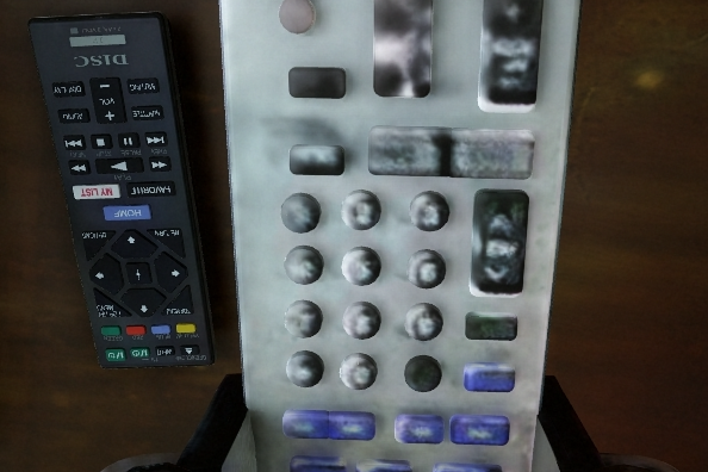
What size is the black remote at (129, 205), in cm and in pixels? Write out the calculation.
Real size ≈ 12.7 cm
Edges: (97, 14), (156, 366)
Size in the image = √((156 − 97)² + (366 − 14)²) = 357 px
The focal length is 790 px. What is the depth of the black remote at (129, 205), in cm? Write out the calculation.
Distance = focal length × real size / size in the image = 790 × 12.7 / 357 = 28.1 cm
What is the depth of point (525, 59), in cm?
10.6
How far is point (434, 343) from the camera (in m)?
0.123
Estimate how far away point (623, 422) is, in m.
0.323
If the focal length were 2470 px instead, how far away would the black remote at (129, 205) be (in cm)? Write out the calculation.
Distance = focal length × real size / size in the image = 2470 × 12.7 / 357 = 87.9 cm
